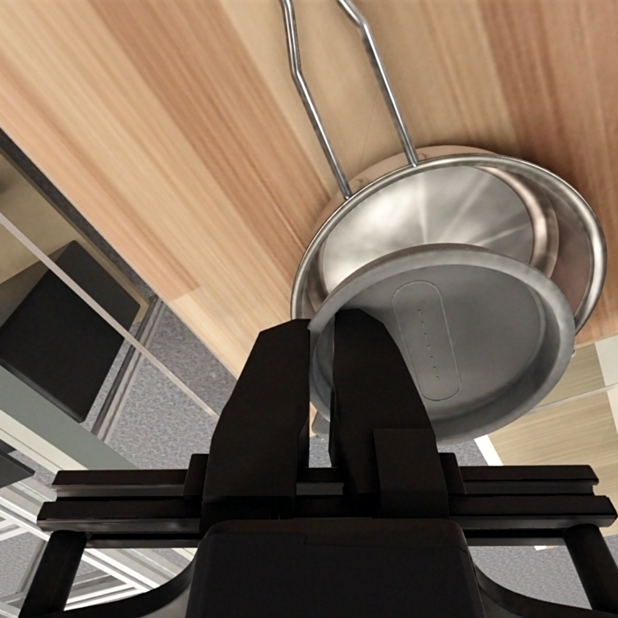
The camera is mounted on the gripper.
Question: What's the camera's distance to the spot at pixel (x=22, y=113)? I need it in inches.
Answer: 5.6 inches

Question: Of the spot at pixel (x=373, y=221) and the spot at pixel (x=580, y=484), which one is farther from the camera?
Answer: the spot at pixel (x=373, y=221)

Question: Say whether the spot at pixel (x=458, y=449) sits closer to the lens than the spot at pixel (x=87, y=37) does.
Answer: no

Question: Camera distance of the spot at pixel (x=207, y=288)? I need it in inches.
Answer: 7.2 inches

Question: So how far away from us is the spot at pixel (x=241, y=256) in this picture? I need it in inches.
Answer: 6.8 inches

